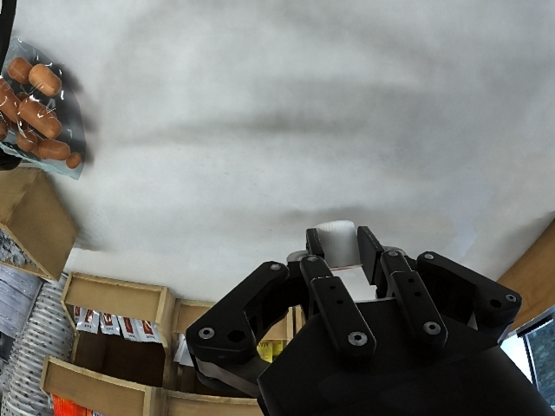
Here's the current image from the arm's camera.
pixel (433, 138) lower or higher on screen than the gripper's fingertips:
higher
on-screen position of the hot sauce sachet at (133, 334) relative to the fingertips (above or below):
below
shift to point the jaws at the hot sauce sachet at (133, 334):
9.3 inches to the left; 7.4 inches down
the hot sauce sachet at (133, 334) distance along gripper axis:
2.8 inches
